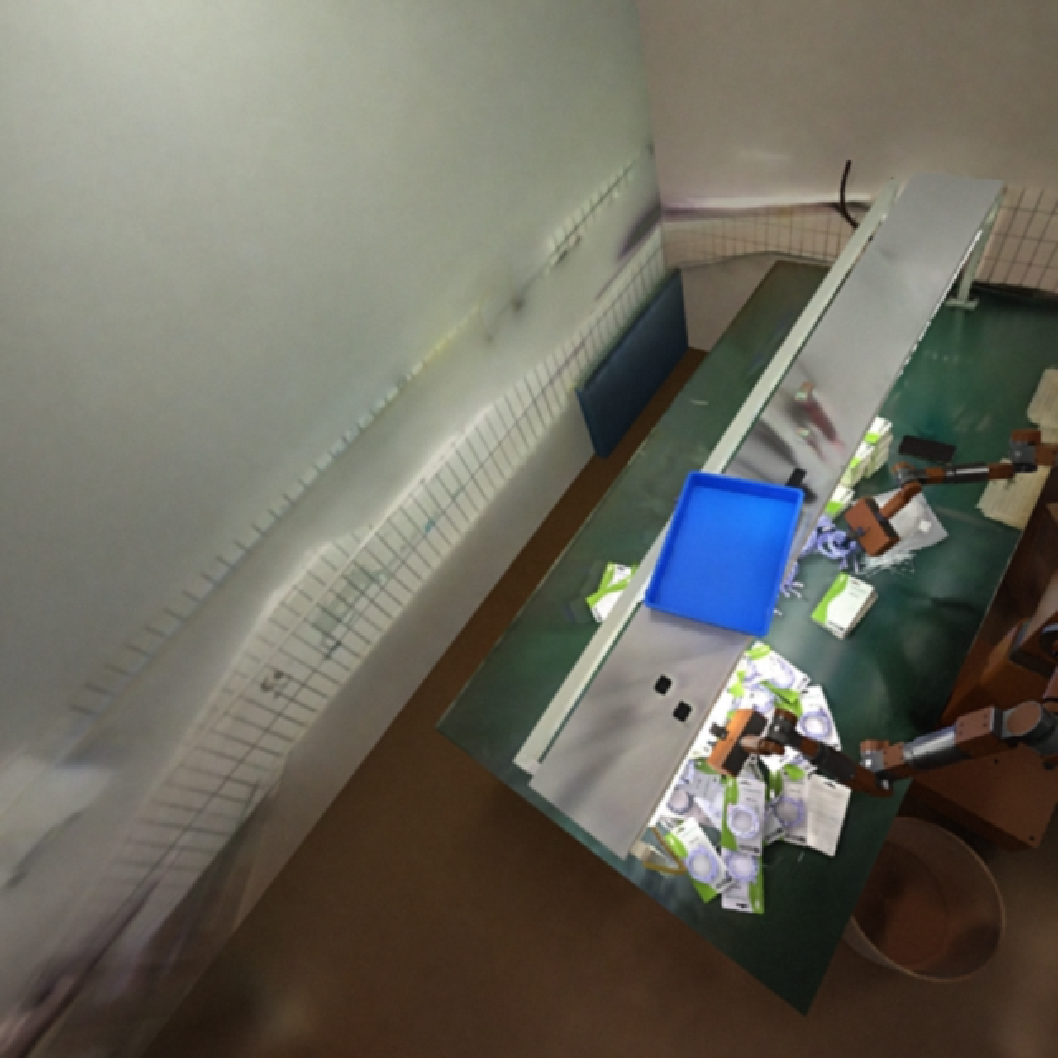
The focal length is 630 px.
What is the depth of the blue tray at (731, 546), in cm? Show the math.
Actual size ≈ 30.1 cm
Edges: (666, 533), (785, 565)
Apparent size = sqrt((785 - 666)^2 + (565 - 533)^2) = 123 px
Distance = focal length * actual size / apparent size = 630 * 30.1 / 123 = 154.2 cm
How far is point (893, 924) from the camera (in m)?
2.076
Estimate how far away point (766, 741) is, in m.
1.343
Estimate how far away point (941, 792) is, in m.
2.006
